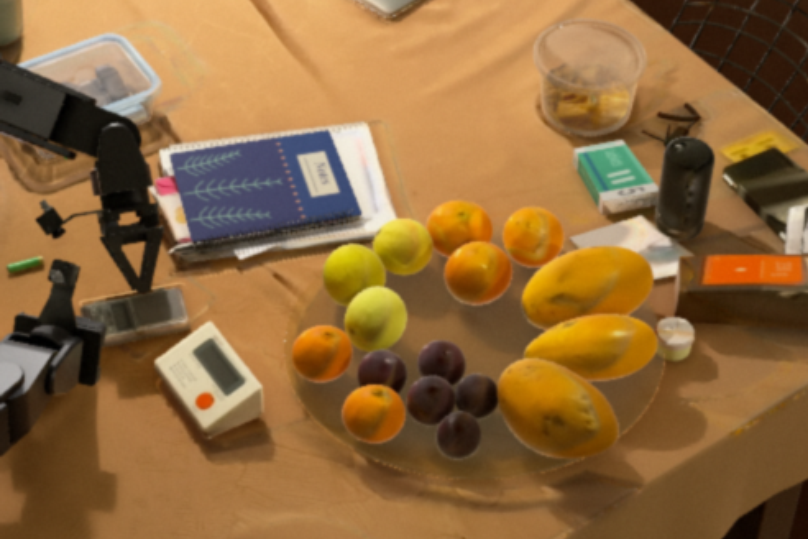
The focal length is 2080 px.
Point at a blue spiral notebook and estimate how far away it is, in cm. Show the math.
Position in the image: (266, 196)
Edge pixels: (182, 204), (348, 176)
Span in pixels = √((348 - 182)² + (204 - 176)²) = 168 px
Real span ≈ 21.2 cm
Depth = focal length · real span / span in pixels = 2080 · 21.2 / 168 = 262.5 cm
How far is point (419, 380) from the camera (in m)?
2.39
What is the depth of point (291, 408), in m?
2.42
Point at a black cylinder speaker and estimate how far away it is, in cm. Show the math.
Position in the image: (674, 193)
Edge pixels: (676, 241), (692, 138)
Span in pixels = √((692 - 676)² + (241 - 138)²) = 104 px
Real span ≈ 13.7 cm
Depth = focal length · real span / span in pixels = 2080 · 13.7 / 104 = 274.0 cm
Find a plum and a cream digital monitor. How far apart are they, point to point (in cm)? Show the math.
Plum: pixel (462, 439), depth ≈ 233.9 cm
Cream digital monitor: pixel (199, 388), depth ≈ 238.6 cm
Gap in the image plane ≈ 30.7 cm
Depth gap = 238.6 - 233.9 = 4.7 cm
Total distance = √(gap in the image plane² + depth gap²) = √(30.7² + 4.7²) = 31.1 cm
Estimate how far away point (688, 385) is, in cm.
248.1
